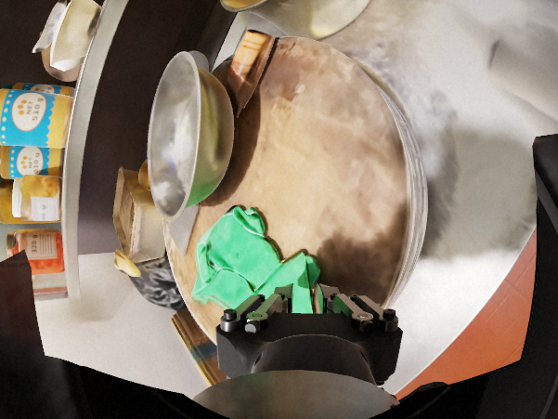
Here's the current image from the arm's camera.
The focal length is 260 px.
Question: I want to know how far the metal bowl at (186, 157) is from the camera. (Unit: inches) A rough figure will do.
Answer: 13 in, roughly.

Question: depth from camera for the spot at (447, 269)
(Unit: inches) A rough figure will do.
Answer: Looks like 9 in.

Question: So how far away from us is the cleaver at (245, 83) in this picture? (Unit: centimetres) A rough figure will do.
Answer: Somewhere near 27 cm.

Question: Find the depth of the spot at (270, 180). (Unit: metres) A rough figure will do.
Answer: Around 0.27 m.

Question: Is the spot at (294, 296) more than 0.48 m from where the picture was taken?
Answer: No

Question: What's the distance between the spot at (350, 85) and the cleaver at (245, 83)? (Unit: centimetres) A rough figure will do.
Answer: roughly 12 cm

